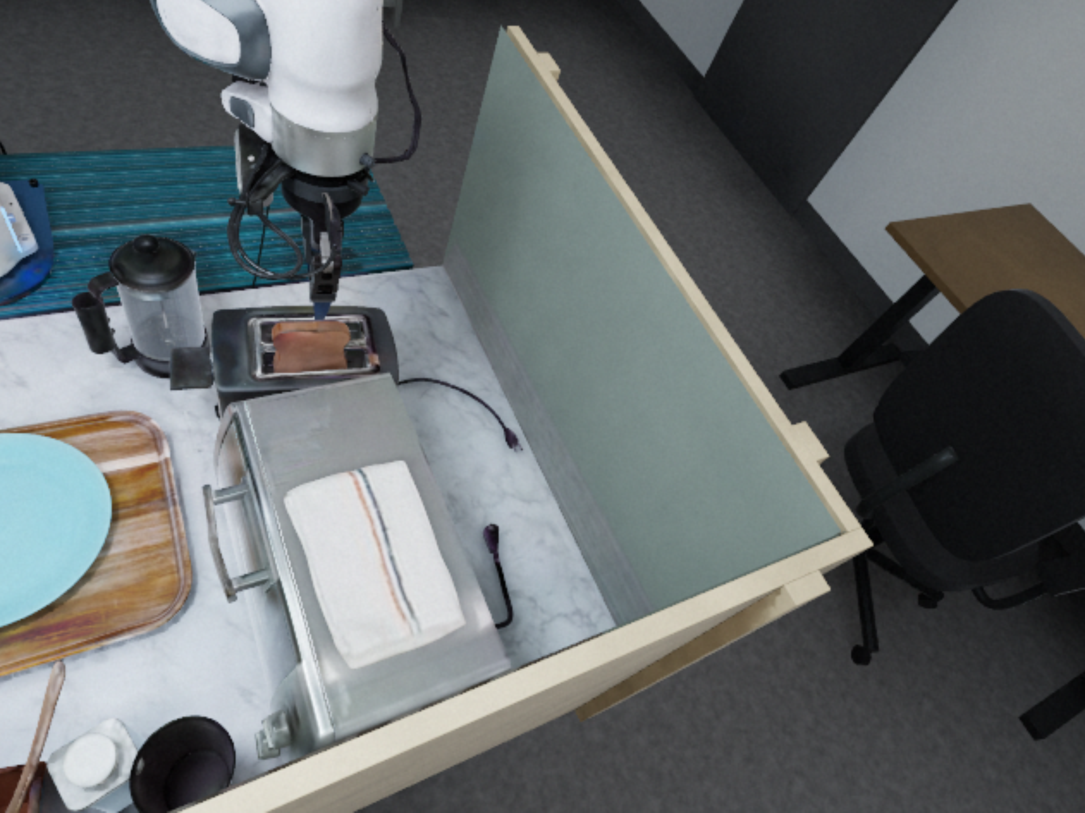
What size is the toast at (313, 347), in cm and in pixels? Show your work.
Actual size ≈ 8.2 cm
Endpoints: (275, 347), (345, 347)
Apparent size = 345 − 275 = 70 px
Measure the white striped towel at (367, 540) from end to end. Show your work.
Actual size ≈ 20.3 cm
Endpoints: (344, 472), (406, 651)
Apparent size = √((406 − 344)² + (651 − 472)²) = 189 px
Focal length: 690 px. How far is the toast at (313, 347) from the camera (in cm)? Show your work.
Distance = focal length × actual size ÷ apparent size = 690 × 8.2 ÷ 70 = 80.8 cm
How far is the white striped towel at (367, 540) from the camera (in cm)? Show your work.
Distance = focal length × actual size ÷ apparent size = 690 × 20.3 ÷ 189 = 74.1 cm
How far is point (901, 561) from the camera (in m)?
1.74
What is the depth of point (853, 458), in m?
1.86
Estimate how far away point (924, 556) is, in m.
1.71
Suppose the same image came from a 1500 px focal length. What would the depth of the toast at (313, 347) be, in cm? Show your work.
Distance = focal length × actual size ÷ apparent size = 1500 × 8.2 ÷ 70 = 175.7 cm
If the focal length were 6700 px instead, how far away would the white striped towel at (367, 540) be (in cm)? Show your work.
Distance = focal length × actual size ÷ apparent size = 6700 × 20.3 ÷ 189 = 719.6 cm
